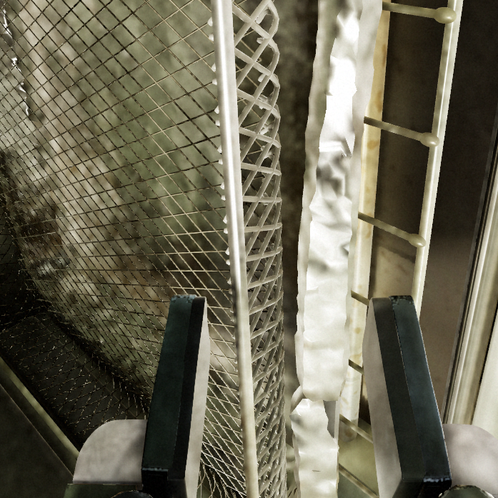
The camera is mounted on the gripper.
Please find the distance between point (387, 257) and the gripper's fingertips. 11.8 centimeters from the fingertips.
